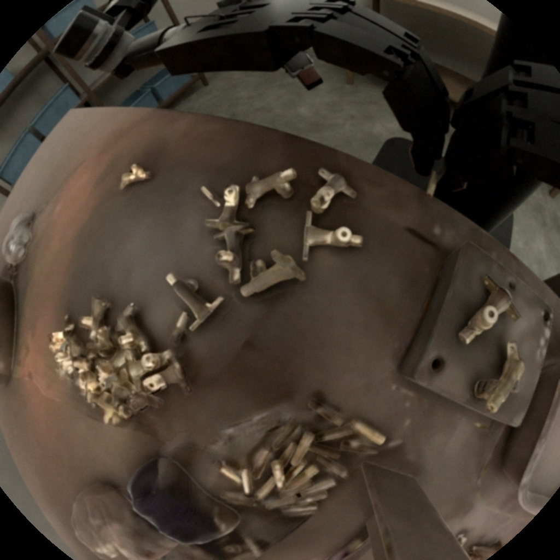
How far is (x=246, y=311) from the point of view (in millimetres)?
168

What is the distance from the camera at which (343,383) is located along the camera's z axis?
14.3 centimetres

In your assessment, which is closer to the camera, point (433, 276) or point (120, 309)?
point (433, 276)

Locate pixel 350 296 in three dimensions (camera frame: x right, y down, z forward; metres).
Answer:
(0.048, 0.011, 0.158)

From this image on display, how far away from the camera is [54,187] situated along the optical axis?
312 millimetres

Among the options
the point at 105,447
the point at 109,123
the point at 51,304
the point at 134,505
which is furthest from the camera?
the point at 109,123

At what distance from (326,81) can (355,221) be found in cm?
197.4

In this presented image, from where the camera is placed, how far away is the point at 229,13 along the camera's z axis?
121 millimetres

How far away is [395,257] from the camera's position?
0.16 metres

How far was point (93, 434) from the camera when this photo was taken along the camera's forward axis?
16.1 cm

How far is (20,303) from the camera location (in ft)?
0.81

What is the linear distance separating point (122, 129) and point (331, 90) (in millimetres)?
1680

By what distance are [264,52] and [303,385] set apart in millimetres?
231

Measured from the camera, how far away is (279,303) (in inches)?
6.52

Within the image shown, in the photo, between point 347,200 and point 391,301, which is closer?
point 391,301

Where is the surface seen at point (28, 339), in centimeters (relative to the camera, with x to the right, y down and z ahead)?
(-39.3, 9.3, 21.7)

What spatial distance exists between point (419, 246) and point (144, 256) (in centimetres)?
23.6
